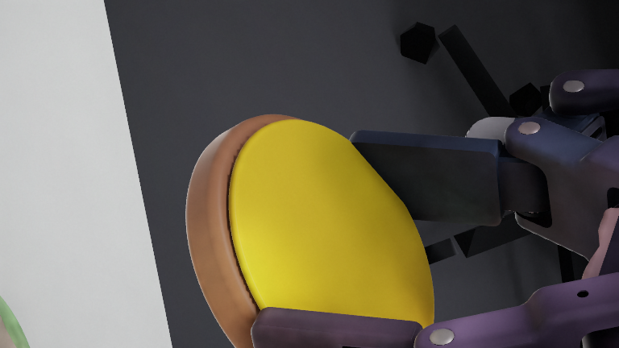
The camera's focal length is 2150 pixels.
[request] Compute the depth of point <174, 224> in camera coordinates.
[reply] 237.7 centimetres
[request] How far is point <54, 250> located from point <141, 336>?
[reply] 4.8 centimetres
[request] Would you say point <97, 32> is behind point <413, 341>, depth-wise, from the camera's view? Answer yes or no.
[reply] yes
